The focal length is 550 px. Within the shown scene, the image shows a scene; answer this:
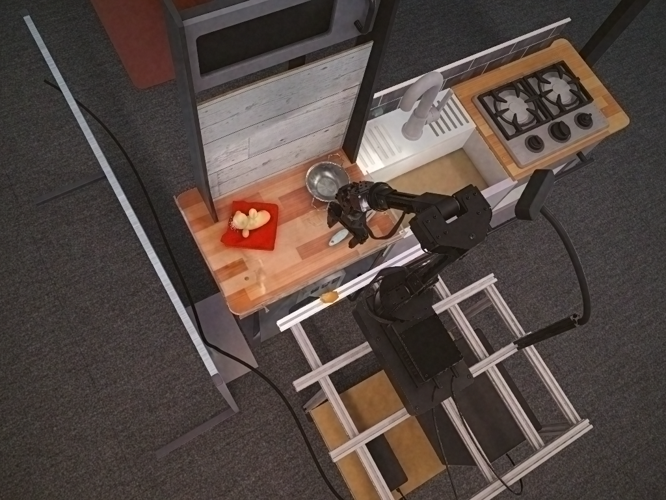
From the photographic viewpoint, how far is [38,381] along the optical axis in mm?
1444

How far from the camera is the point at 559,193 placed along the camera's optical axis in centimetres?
189.2

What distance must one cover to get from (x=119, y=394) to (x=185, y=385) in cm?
17.2

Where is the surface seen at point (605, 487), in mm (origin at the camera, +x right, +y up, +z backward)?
(777, -675, -1559)

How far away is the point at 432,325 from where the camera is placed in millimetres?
999

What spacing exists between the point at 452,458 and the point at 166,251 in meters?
0.973

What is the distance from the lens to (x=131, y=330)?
5.001 feet

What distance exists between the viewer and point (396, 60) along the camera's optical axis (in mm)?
1994

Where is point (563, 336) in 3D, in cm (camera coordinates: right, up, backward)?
(71.8, -27.0, -170.4)

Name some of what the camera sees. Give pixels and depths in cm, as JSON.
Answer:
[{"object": "silver metal pan", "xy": [317, 182], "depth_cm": 118.2}, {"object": "tap spout", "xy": [430, 90], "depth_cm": 110.8}, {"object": "yellow plush toy", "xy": [255, 217], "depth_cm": 110.4}]

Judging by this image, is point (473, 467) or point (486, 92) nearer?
point (486, 92)

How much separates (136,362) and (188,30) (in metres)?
1.053

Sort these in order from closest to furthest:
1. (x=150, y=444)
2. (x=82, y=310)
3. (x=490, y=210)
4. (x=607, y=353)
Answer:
(x=490, y=210), (x=150, y=444), (x=82, y=310), (x=607, y=353)

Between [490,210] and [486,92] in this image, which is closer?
[490,210]

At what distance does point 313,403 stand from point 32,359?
77.7 cm

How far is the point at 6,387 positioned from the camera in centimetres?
142.8

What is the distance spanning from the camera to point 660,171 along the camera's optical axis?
198.8 centimetres

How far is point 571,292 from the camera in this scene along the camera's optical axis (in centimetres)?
176.2
